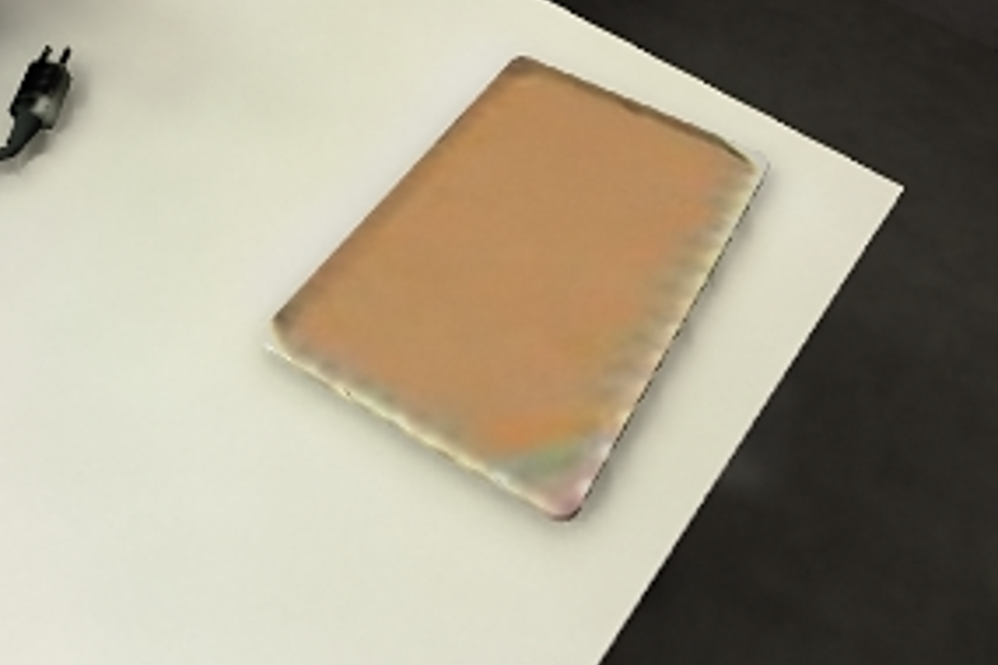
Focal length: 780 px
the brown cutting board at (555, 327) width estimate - 7 in
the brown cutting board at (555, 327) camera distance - 17 in
